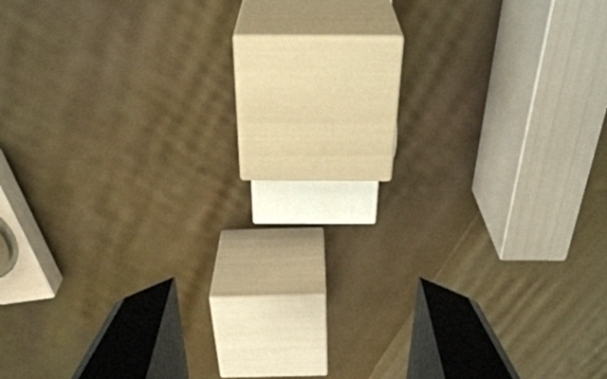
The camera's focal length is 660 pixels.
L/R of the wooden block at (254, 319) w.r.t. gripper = left
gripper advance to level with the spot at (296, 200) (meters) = 0.038
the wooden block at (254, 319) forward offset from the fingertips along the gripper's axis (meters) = 0.024
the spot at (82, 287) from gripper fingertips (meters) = 0.090
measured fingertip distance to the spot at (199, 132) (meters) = 0.061
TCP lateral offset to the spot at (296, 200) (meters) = left by 0.002
